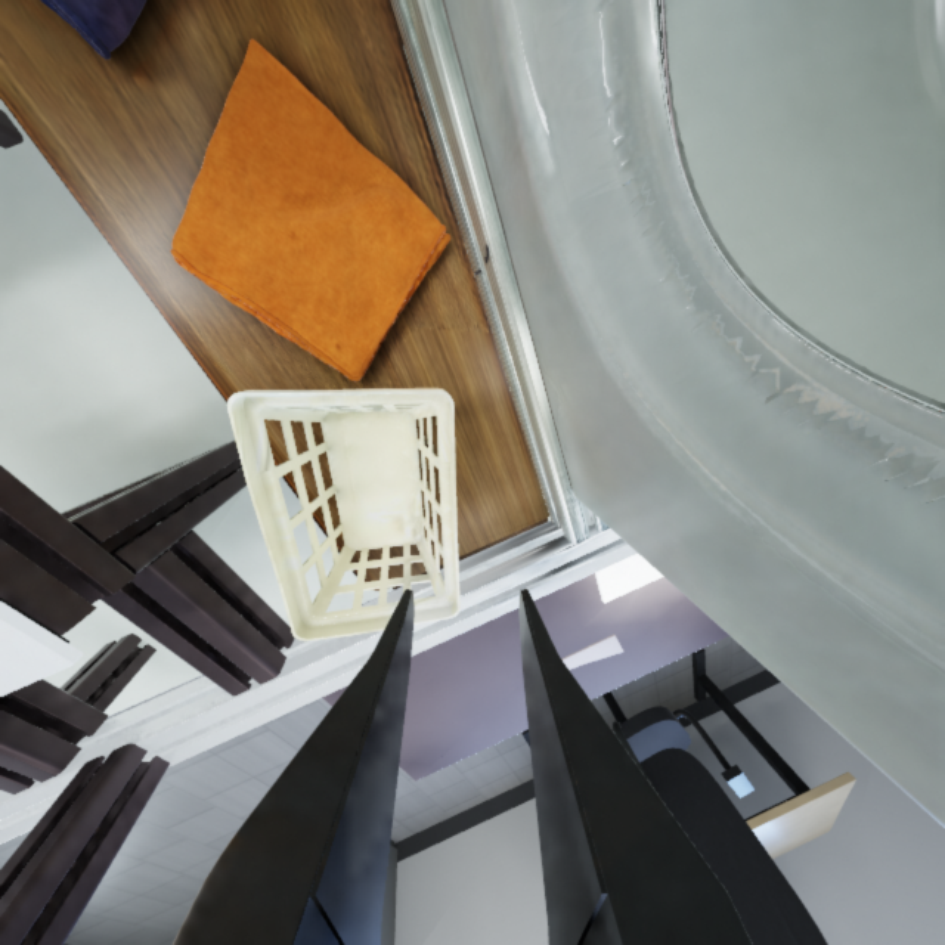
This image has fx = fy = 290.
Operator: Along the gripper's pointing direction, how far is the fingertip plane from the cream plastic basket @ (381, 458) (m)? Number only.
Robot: 0.109
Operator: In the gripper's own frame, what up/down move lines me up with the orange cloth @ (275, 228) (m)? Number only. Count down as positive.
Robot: -0.149
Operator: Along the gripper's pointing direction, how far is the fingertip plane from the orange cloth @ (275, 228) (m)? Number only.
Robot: 0.094
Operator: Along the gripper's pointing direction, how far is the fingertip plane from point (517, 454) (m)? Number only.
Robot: 0.130
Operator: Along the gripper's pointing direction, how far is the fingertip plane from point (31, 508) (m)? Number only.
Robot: 0.031
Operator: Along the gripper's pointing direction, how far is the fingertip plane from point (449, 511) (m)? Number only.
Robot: 0.064
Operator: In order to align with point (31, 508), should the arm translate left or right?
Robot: left
